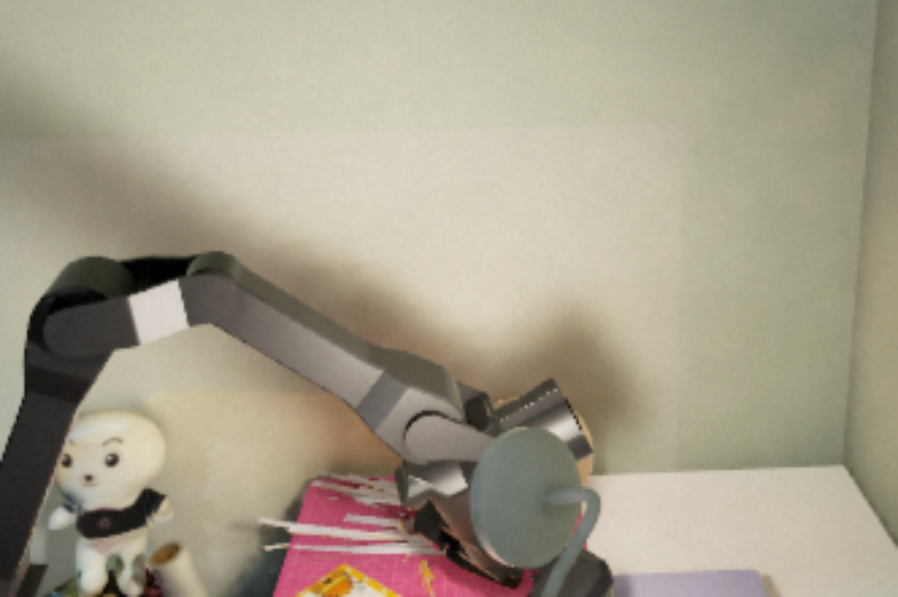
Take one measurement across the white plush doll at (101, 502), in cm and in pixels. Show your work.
Actual size ≈ 11.4 cm
Edges: (62, 502), (170, 502)
Apparent size = 170 − 62 = 108 px
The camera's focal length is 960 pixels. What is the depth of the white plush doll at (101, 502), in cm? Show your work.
Distance = focal length × actual size / apparent size = 960 × 11.4 / 108 = 101.3 cm
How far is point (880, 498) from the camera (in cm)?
102.8
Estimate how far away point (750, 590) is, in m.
0.863
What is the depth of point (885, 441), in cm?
100.9
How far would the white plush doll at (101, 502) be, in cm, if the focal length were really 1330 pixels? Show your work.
Distance = focal length × actual size / apparent size = 1330 × 11.4 / 108 = 140.4 cm
